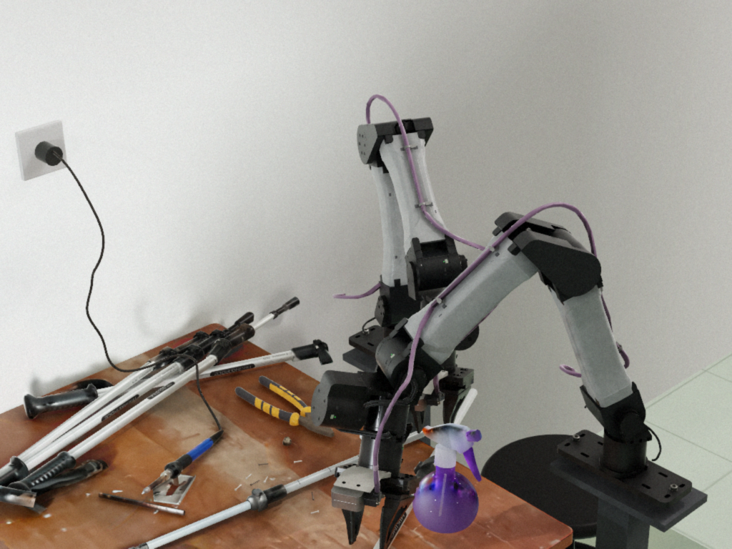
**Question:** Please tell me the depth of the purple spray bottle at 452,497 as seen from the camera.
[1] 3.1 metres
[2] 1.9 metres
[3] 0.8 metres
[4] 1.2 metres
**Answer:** 2

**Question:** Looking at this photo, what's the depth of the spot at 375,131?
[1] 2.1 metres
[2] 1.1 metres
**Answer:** 1

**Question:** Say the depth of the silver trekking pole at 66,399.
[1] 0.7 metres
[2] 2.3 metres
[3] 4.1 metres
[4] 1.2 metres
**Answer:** 2

